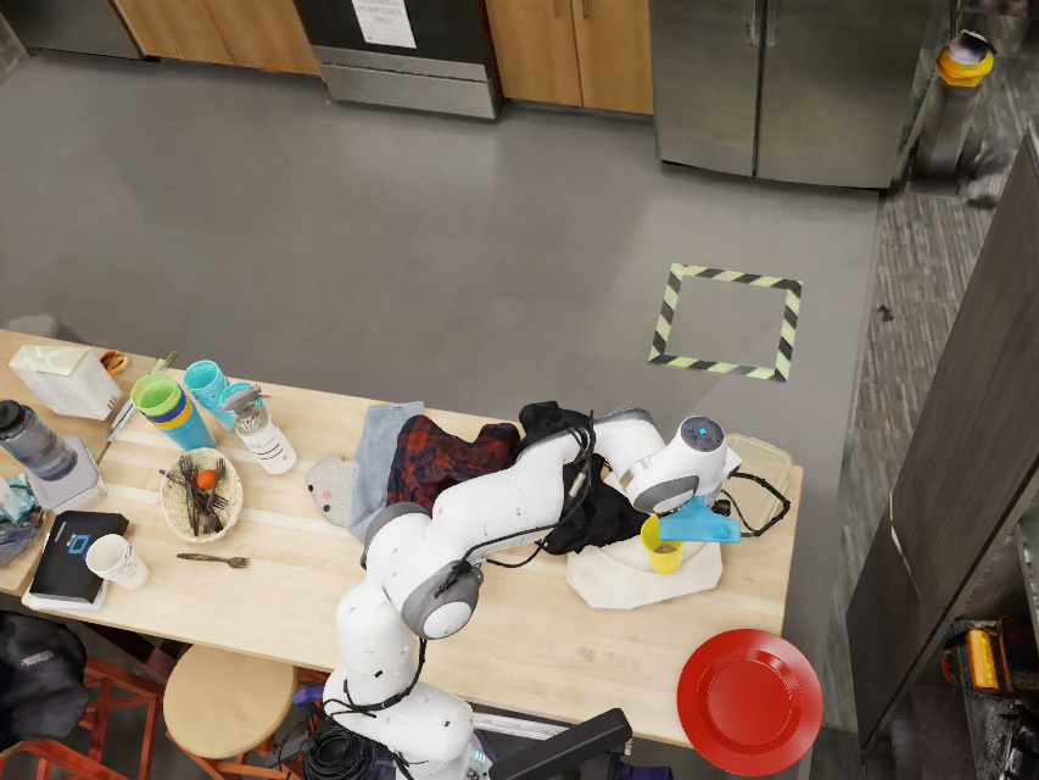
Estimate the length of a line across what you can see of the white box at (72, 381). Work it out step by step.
Actual size ≈ 20.1 cm
Edges: (39, 346), (105, 417)
Size in the image = √((105 - 39)² + (417 - 346)²) = 97 px
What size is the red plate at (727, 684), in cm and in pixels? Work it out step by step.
Actual size ≈ 26.1 cm
Edges: (749, 628), (749, 776)
Size in the image = 776 - 628 = 148 px
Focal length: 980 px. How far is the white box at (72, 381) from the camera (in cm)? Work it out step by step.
Depth = focal length × actual size / size in the image = 980 × 20.1 / 97 = 203.1 cm
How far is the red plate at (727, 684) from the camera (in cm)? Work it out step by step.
Depth = focal length × actual size / size in the image = 980 × 26.1 / 148 = 172.8 cm
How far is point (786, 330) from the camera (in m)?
3.439
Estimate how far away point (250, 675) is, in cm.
217.4
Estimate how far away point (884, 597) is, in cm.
230.1
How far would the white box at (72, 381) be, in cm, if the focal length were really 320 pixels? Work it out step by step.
Depth = focal length × actual size / size in the image = 320 × 20.1 / 97 = 66.3 cm
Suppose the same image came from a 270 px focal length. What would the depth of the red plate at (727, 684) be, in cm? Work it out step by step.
Depth = focal length × actual size / size in the image = 270 × 26.1 / 148 = 47.6 cm
